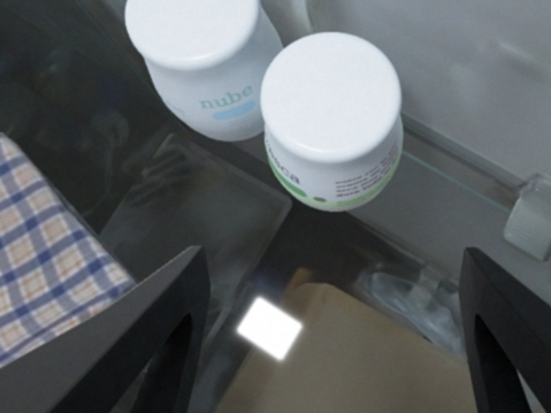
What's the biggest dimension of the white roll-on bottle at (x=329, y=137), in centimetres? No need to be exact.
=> 7 centimetres
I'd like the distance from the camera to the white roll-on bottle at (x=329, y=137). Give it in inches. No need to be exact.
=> 6 inches
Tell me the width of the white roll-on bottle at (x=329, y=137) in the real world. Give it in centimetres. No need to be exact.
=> 4 centimetres
